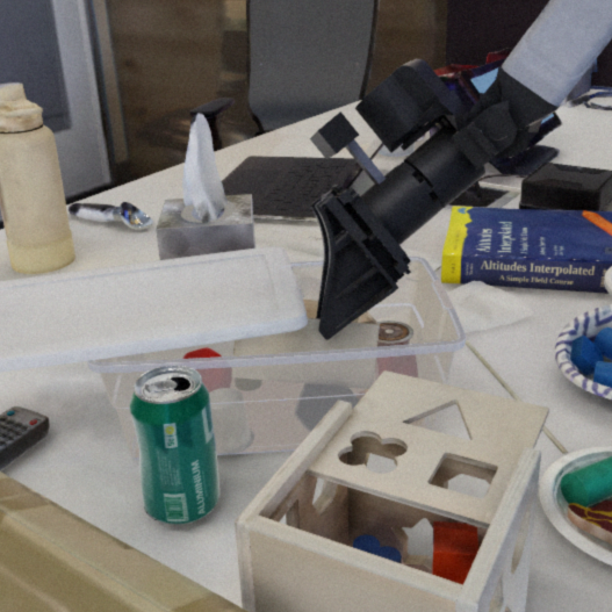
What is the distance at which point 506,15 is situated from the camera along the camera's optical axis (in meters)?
2.221

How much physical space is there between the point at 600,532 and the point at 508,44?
1902mm

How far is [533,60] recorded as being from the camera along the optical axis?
621 mm

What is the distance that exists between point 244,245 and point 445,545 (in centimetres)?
49.8

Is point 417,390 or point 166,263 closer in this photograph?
point 417,390

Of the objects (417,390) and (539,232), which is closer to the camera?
(417,390)

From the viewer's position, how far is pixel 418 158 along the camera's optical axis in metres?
0.700

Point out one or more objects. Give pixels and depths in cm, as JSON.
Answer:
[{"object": "thick blue book", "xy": [512, 246], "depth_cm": 105.4}, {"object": "white bin lid", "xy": [129, 292], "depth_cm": 79.1}]

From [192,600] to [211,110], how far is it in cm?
209.6

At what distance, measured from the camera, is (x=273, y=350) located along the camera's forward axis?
2.400ft

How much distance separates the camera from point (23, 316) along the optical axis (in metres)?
0.757

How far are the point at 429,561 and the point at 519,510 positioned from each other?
0.456 ft

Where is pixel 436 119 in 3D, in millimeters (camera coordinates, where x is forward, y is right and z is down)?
(698, 114, -164)

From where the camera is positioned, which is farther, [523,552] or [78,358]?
[78,358]

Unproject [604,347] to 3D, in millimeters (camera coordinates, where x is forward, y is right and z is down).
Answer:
(833, 308, 43)

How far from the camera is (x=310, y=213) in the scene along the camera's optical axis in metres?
1.293

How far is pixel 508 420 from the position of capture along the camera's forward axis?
0.553m

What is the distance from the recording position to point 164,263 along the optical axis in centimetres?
85.3
